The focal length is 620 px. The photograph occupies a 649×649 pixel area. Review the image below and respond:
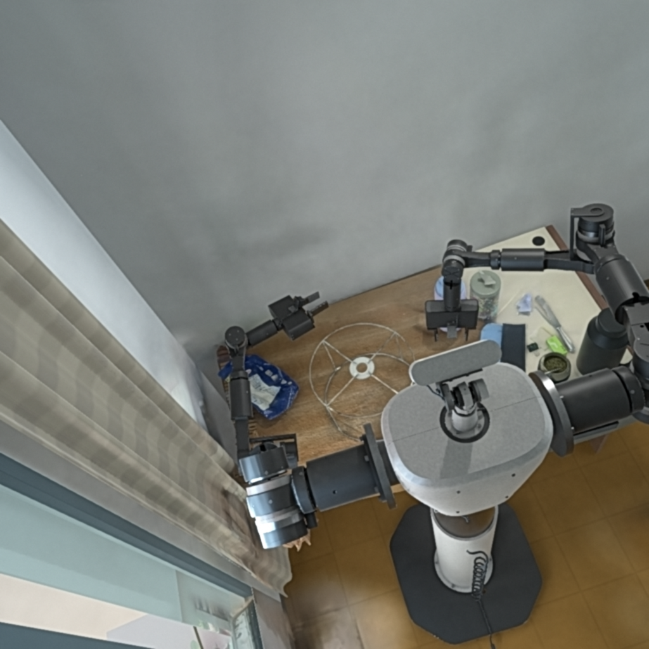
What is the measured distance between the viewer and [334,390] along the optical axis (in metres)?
2.058

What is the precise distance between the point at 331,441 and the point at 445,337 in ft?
1.693

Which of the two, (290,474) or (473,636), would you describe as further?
(473,636)

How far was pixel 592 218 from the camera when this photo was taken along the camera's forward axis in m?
1.419

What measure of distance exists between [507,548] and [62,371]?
189.3 cm

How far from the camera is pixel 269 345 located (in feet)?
7.207

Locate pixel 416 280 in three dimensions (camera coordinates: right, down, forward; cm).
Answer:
(32.8, -15.7, 221.9)

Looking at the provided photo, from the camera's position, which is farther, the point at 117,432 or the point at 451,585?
the point at 451,585

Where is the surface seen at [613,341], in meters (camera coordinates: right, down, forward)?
(0.788, 0.046, 1.697)

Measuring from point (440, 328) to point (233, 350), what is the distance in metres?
0.736

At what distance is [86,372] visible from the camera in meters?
1.091

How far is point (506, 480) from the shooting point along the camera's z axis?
1164 millimetres

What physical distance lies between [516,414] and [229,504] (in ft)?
3.057

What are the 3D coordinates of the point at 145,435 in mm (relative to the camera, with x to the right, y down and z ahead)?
(-371, 230, 1291)

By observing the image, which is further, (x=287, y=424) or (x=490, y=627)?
(x=490, y=627)

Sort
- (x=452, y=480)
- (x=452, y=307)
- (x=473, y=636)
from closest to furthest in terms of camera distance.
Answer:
1. (x=452, y=480)
2. (x=452, y=307)
3. (x=473, y=636)

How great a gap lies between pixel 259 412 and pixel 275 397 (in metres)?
0.073

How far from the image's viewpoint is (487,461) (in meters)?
1.114

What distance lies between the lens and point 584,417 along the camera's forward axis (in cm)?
119.2

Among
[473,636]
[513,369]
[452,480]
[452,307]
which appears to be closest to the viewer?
[452,480]

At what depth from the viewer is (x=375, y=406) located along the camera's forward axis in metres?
2.002

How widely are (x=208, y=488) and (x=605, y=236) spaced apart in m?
1.147

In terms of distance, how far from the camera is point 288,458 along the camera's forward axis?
1624 mm
